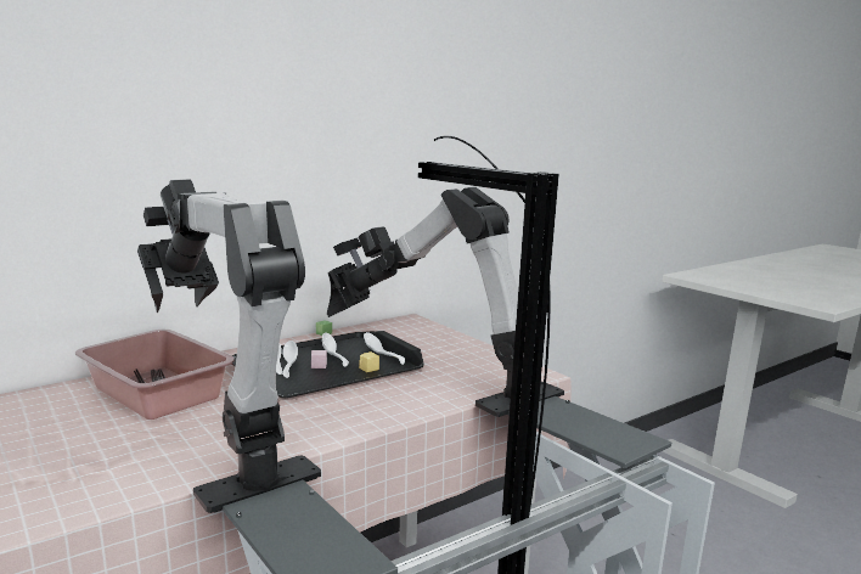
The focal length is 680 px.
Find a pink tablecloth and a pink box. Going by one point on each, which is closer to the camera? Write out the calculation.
Pink tablecloth: at (44, 569), depth ~ 98.4 cm
Pink box: at (200, 375), depth ~ 137.1 cm
Depths: 98.4 < 137.1
Closer to the camera: pink tablecloth
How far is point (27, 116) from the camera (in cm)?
135.5
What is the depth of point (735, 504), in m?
2.406
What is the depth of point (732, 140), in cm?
276.2
